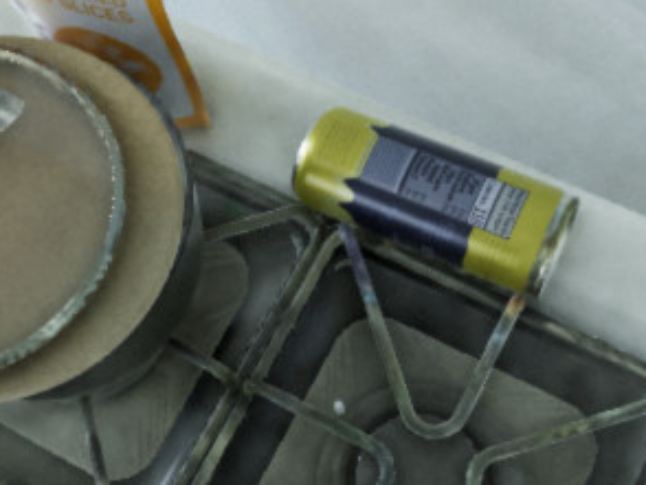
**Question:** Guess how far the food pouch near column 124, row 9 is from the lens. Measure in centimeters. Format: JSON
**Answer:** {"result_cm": 54.8}

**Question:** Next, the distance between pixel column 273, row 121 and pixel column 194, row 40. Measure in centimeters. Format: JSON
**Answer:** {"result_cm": 7.1}

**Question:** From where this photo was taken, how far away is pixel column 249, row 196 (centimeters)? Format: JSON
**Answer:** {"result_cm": 65.3}

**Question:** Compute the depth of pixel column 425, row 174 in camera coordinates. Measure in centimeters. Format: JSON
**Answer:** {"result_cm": 58.0}

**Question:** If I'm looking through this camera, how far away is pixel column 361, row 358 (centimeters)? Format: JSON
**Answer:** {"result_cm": 63.2}

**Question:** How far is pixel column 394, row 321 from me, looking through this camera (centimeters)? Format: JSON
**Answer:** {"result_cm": 63.8}

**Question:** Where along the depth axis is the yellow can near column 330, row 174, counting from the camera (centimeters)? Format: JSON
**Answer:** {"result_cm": 59.1}

